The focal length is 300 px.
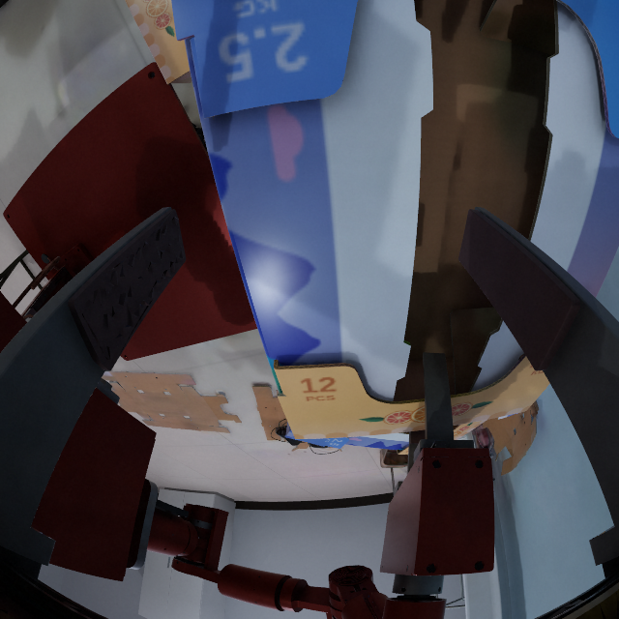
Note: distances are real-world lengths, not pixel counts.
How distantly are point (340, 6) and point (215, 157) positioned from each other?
3.14 inches

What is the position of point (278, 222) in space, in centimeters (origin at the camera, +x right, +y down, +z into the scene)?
(-1.4, -4.0, 13.5)

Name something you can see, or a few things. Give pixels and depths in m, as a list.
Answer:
- flat cardboard sheet (156, 400): 1.468 m

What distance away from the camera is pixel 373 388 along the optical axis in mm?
221

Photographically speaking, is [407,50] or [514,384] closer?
[407,50]

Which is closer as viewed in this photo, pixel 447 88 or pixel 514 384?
pixel 447 88

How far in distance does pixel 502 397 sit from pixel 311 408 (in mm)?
174

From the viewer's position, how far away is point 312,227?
0.137 metres

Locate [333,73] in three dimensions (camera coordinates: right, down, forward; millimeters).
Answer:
(8, -82, 84)

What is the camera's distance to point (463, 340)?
0.903ft

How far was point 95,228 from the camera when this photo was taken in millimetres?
499

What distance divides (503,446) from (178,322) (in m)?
1.648

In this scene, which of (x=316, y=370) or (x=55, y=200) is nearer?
(x=316, y=370)

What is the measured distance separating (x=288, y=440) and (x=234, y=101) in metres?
1.647

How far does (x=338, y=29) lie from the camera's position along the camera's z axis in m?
0.073

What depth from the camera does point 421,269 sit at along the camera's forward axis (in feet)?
0.830

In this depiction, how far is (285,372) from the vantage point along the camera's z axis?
197mm

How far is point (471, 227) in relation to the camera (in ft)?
0.281
